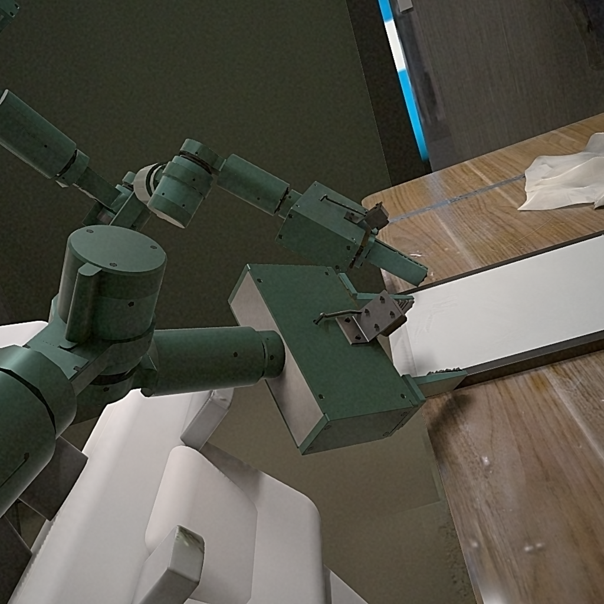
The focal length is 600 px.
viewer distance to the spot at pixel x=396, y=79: 7 feet
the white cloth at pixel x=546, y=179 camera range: 3 feet
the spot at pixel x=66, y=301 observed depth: 1 foot
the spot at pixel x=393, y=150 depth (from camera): 8 feet
